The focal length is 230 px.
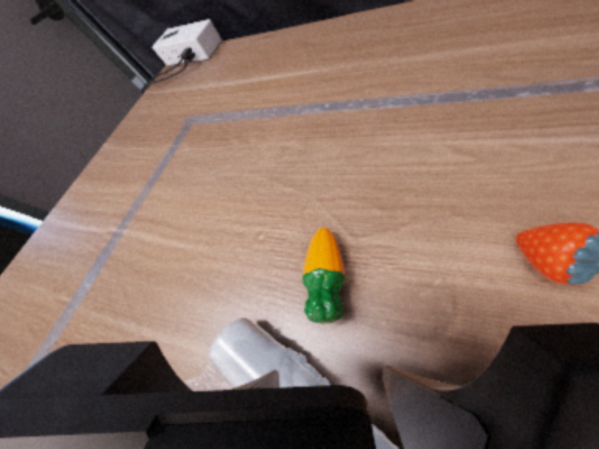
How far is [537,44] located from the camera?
10.26 inches

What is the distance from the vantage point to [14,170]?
4.362ft

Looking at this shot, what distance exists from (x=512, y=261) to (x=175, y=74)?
71.7cm

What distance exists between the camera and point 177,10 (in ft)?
1.844

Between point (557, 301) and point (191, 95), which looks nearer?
point (557, 301)

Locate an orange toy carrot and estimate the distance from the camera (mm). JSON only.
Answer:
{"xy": [320, 253], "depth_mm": 208}

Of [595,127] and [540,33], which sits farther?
[540,33]

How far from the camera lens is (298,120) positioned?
35.8 centimetres

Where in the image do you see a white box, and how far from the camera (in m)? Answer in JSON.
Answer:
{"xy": [197, 38], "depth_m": 0.527}

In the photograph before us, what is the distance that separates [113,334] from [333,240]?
11.23 inches

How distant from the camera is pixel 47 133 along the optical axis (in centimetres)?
141.1

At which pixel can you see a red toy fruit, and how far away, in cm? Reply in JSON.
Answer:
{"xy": [554, 256], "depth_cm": 13.8}

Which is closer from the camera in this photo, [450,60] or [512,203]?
[512,203]

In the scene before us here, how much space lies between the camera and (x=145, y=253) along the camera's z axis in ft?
1.132

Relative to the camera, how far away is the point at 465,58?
293 mm

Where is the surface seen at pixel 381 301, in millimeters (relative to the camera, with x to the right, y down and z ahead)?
(78, 71, 203)

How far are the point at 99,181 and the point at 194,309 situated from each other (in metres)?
0.363

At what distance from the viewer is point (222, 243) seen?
303 mm

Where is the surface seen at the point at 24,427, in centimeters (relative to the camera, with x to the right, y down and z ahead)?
(-3.5, 2.7, 3.5)

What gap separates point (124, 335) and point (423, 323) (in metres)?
0.327
